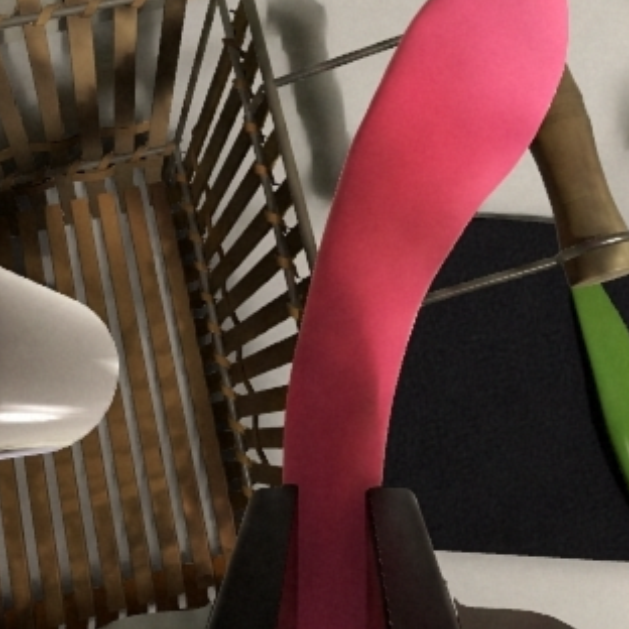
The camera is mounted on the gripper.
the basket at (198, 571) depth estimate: 27.0 centimeters
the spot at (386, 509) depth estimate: 8.3 centimeters
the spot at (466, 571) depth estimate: 27.2 centimeters
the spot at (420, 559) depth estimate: 7.0 centimeters
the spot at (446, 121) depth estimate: 10.5 centimeters
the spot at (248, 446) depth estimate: 26.0 centimeters
